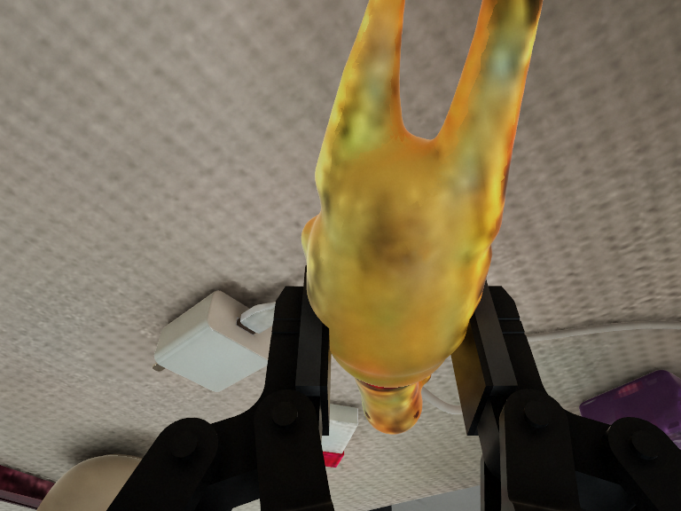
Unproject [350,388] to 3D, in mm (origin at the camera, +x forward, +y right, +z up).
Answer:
(358, 7, -94)

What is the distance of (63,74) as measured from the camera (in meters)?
0.197

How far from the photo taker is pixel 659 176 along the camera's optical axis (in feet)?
0.746

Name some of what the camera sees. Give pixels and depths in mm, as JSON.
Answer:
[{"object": "white charger plug", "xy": [197, 351], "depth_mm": 279}, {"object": "pale plug", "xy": [265, 313], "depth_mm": 272}, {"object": "thin cable", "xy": [534, 336], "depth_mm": 307}, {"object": "yellow rubber chicken", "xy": [426, 200], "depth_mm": 93}]

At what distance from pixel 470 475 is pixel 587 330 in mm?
227

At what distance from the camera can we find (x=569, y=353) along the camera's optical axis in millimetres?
326

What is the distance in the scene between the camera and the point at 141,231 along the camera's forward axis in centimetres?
25.5

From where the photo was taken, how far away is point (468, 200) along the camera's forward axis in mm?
93

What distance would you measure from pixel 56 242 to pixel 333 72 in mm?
171

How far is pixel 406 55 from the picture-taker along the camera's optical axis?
0.624 ft

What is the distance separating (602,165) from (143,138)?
0.202 metres

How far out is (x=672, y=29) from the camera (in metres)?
0.182

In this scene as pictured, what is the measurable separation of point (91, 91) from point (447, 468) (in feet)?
1.346

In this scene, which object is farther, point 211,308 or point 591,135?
point 211,308

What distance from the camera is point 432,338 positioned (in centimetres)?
10.8

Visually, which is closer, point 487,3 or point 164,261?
point 487,3

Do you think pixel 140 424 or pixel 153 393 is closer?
pixel 153 393

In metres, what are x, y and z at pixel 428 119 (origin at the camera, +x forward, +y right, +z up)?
(0.209, 0.037, 0.056)
